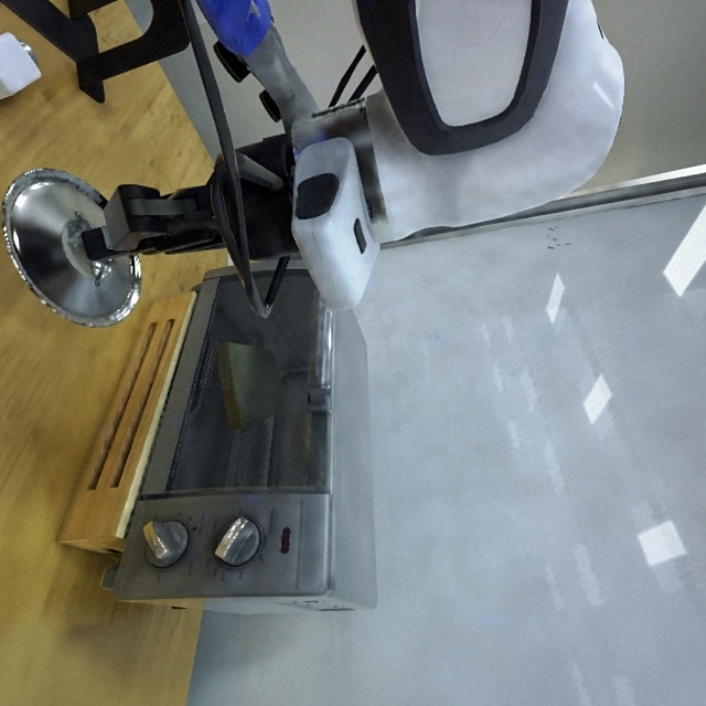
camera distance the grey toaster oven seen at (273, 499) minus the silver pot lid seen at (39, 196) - 2.9 inches.
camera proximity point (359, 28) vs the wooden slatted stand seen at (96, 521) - Point (359, 28).
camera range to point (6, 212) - 10.0 inches.
